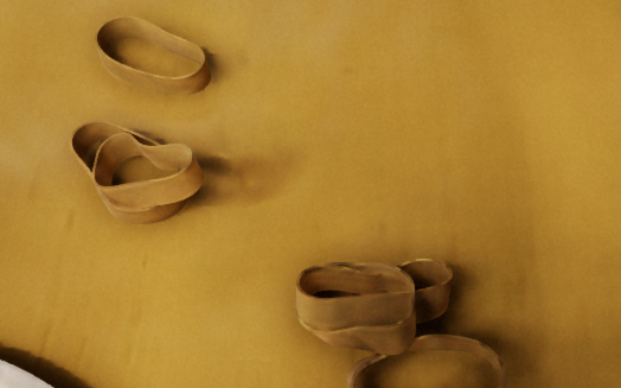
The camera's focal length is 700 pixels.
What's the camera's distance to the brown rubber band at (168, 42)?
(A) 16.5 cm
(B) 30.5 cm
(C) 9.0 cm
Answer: (B) 30.5 cm
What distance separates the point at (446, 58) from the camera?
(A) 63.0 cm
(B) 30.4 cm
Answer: (B) 30.4 cm
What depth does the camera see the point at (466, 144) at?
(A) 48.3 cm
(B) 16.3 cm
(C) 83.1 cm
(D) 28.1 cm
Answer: (D) 28.1 cm
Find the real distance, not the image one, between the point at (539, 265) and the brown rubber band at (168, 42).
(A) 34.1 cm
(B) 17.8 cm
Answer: (B) 17.8 cm
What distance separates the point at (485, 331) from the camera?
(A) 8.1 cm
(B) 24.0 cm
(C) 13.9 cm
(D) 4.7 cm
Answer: (B) 24.0 cm
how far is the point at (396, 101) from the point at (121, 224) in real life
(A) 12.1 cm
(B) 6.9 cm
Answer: (A) 12.1 cm
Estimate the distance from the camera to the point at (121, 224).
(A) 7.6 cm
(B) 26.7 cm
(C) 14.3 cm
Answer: (B) 26.7 cm
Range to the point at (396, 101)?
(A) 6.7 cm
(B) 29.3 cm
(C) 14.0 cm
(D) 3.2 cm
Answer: (B) 29.3 cm
